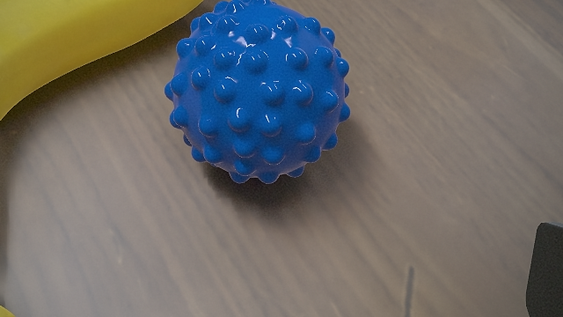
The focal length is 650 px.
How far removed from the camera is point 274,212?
0.747 ft

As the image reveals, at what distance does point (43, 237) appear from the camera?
220 millimetres

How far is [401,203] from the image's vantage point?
231mm

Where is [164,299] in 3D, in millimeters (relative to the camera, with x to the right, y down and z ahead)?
(-38, 45, 209)

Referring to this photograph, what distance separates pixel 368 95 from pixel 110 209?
10.8 centimetres

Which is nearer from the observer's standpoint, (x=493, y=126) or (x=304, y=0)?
(x=493, y=126)

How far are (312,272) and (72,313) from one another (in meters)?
0.078

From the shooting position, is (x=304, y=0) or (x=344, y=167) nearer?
(x=344, y=167)

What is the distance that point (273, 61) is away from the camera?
0.192m

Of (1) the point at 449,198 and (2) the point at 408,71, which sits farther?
(2) the point at 408,71

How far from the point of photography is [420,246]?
8.73 inches

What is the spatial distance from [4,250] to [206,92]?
8.9cm

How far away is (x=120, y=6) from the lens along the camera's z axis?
24.2 centimetres

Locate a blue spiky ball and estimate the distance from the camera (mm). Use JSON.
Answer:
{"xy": [252, 100], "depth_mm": 191}

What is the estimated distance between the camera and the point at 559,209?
0.759ft

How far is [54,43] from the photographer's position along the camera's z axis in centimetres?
23.5

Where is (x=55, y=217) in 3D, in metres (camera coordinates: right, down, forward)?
(-0.078, 0.021, 0.224)

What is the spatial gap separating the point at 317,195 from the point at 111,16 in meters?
0.102
